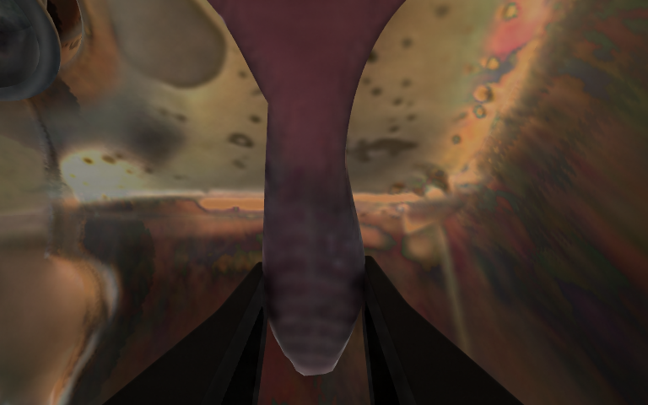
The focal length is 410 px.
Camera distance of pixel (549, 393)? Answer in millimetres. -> approx. 147 mm
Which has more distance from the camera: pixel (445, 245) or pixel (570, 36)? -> pixel (445, 245)
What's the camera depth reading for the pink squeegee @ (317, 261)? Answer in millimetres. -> approx. 120 mm
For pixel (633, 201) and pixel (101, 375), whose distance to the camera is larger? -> pixel (101, 375)
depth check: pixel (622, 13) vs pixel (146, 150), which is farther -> pixel (146, 150)
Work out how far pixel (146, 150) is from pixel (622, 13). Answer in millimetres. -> approx. 197 mm
